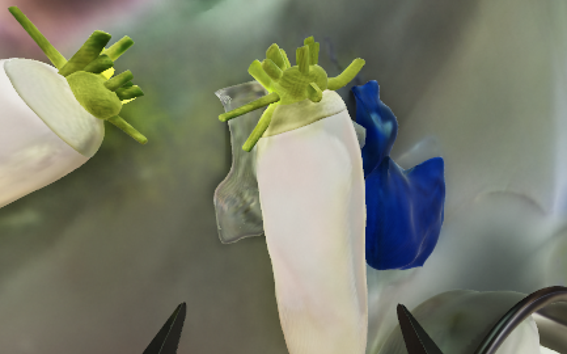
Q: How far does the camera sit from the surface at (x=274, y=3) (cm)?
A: 23
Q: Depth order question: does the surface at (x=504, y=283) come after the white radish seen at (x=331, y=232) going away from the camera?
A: Yep
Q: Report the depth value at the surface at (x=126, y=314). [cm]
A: 19
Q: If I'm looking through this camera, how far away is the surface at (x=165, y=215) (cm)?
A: 20
